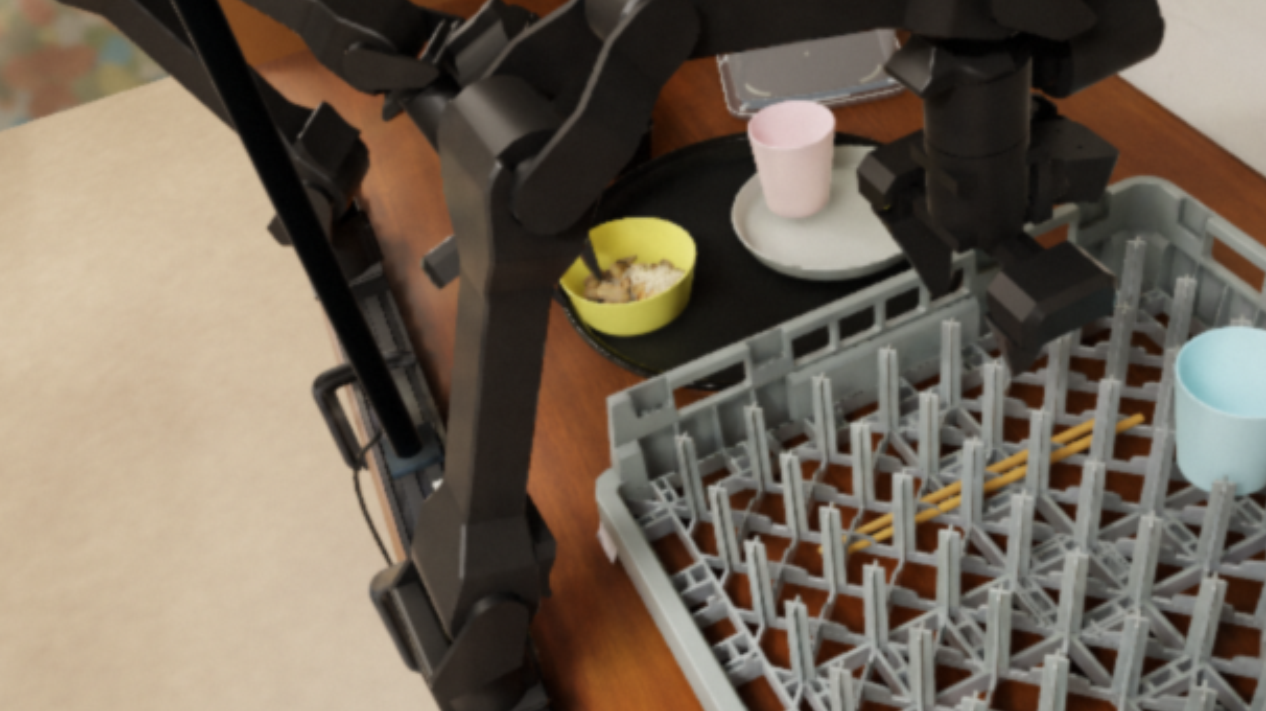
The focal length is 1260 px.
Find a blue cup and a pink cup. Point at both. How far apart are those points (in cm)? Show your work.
Blue cup: pixel (1227, 427), depth ≈ 72.4 cm
Pink cup: pixel (803, 130), depth ≈ 114.7 cm
Offset in the image plane ≈ 33.1 cm
Depth offset = 114.7 − 72.4 = 42.3 cm
Total distance = √(offset in the image plane² + depth offset²) = √(33.1² + 42.3²) = 53.7 cm
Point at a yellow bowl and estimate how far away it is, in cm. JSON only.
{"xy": [625, 239], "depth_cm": 112.1}
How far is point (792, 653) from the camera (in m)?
0.78
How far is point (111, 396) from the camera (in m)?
2.33
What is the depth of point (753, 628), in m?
0.85
